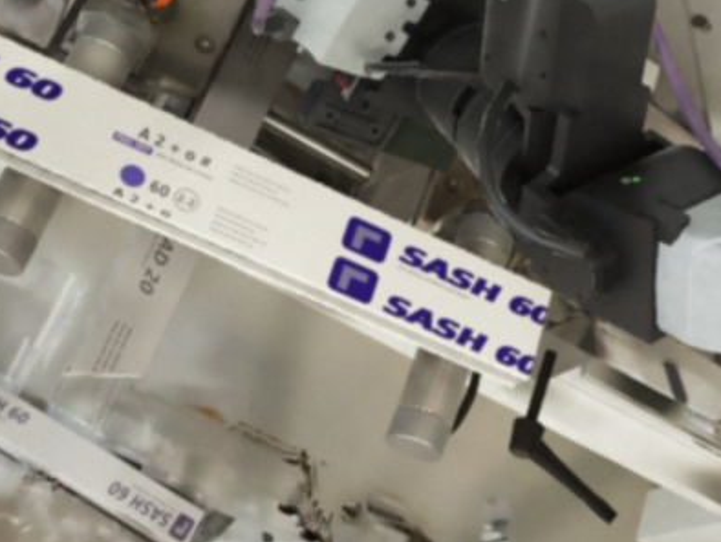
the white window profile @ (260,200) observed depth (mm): 693
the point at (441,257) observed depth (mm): 721
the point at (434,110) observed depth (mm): 643
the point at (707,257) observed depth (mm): 505
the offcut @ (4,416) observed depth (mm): 1559
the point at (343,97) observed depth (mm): 682
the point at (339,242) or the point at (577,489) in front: point at (339,242)
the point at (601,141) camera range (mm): 568
